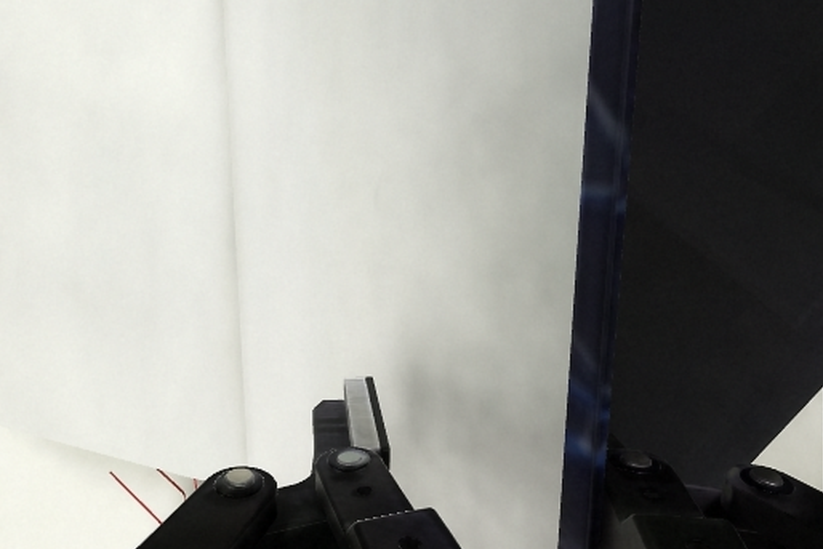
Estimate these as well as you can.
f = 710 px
Lining up the fingers on pixel [31, 167] means moving them 16.0 centimeters left and 4.0 centimeters up.
Counting only the direction the gripper points, pixel [31, 167] is ahead of the jaw tips by 18.4 centimeters.
